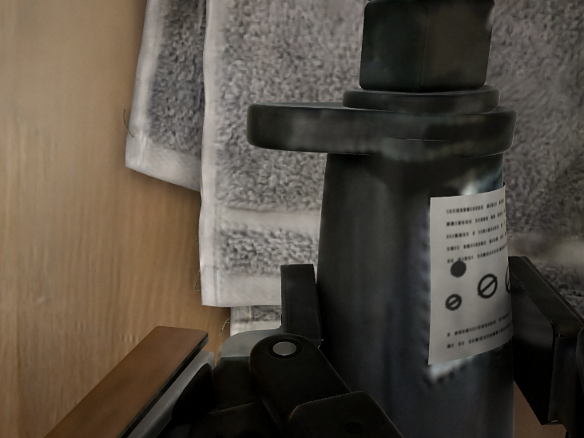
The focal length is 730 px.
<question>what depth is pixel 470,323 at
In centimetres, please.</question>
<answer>14.3cm</answer>
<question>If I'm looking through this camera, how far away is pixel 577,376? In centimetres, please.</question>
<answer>12.7cm</answer>
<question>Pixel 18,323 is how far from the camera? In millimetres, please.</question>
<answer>284mm</answer>
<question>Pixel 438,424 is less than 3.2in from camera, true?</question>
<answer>no</answer>
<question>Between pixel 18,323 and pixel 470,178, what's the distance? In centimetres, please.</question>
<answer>20.9cm</answer>
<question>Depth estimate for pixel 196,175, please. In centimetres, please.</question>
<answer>26.6cm</answer>
